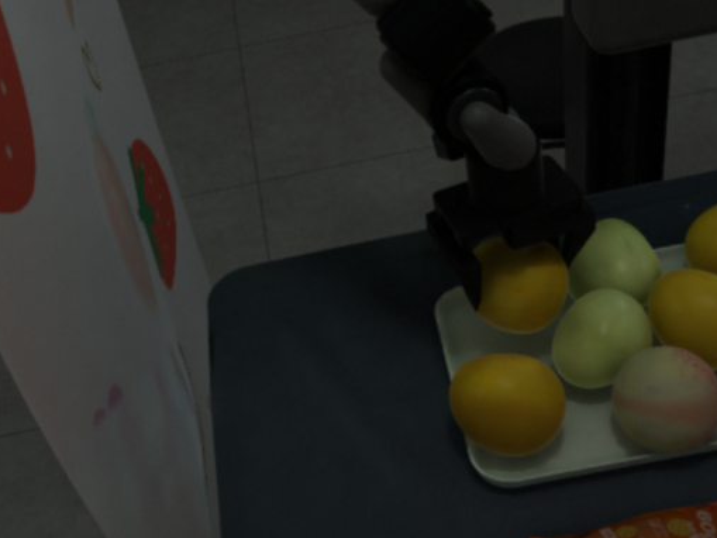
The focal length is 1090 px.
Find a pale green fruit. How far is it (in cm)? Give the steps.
Position in the image: (606, 342)
Opposite edges: (559, 374), (638, 301)
Span in pixels = sqrt((638 - 559)^2 + (374 - 301)^2) = 108 px
True span ≈ 8.4 cm
Distance from the camera = focal length * true span / span in pixels = 1090 * 8.4 / 108 = 84.8 cm
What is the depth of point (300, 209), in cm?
231.6
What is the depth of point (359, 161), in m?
2.41
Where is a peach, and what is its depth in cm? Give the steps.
Position in the image: (650, 410)
Opposite edges: (628, 359), (707, 438)
Span in pixels = sqrt((707 - 628)^2 + (438 - 359)^2) = 112 px
True span ≈ 7.9 cm
Distance from the camera = focal length * true span / span in pixels = 1090 * 7.9 / 112 = 76.9 cm
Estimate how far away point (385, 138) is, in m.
2.46
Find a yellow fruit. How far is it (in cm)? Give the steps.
Position in the image: (490, 411)
Opposite edges: (449, 404), (566, 404)
Span in pixels = 566 - 449 = 117 px
True span ≈ 8.7 cm
Distance from the camera = focal length * true span / span in pixels = 1090 * 8.7 / 117 = 81.1 cm
